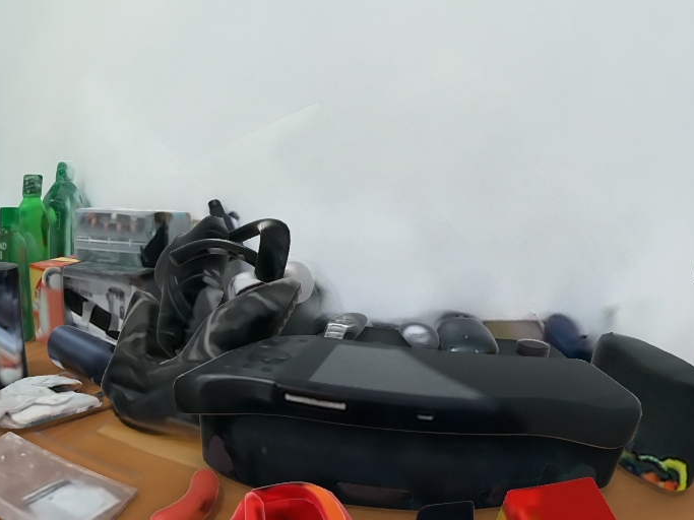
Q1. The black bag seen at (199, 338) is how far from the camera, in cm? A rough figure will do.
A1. 26 cm from the camera.

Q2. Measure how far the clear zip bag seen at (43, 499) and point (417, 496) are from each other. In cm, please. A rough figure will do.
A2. Somewhere around 23 cm.

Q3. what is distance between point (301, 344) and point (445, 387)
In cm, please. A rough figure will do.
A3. Best guess: 12 cm.

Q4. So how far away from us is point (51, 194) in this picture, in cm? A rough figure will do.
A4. Maybe 43 cm.

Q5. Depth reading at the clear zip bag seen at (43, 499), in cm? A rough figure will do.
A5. I'd estimate 14 cm.

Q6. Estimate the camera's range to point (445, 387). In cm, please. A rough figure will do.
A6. Somewhere near 22 cm.

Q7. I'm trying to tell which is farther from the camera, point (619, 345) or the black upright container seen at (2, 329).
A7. It would be point (619, 345).

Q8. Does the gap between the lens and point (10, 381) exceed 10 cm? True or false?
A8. True

